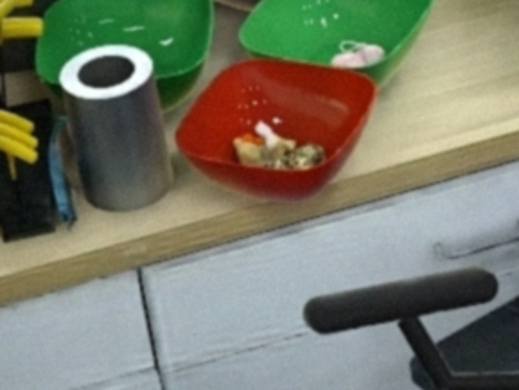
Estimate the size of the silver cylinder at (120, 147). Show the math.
Actual size ≈ 18.3 cm
Opposite edges: (101, 46), (133, 209)
Size in the image = √((133 - 101)² + (209 - 46)²) = 166 px
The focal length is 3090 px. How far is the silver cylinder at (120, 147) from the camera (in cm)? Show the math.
Depth = focal length · actual size / size in the image = 3090 · 18.3 / 166 = 340.6 cm
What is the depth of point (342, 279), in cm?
349.7
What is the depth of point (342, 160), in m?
3.36
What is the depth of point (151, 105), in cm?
337.2
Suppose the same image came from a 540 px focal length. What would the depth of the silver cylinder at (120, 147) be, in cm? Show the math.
Depth = focal length · actual size / size in the image = 540 · 18.3 / 166 = 59.5 cm
